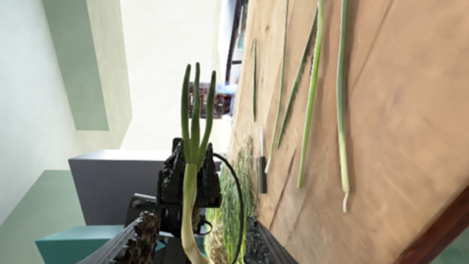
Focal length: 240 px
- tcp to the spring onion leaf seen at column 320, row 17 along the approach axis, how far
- 31.3 centimetres
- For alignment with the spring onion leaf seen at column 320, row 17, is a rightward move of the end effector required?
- Yes
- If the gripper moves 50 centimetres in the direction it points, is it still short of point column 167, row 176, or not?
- No
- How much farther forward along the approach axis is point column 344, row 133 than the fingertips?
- 20.5 centimetres
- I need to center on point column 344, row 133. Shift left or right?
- Right
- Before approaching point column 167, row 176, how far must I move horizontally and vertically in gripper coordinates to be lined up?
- 6.9 centimetres to the left; 12.6 centimetres down
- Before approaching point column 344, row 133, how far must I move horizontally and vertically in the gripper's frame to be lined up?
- 16.7 centimetres to the right; 4.1 centimetres down
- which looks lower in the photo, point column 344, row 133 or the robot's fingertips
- The robot's fingertips
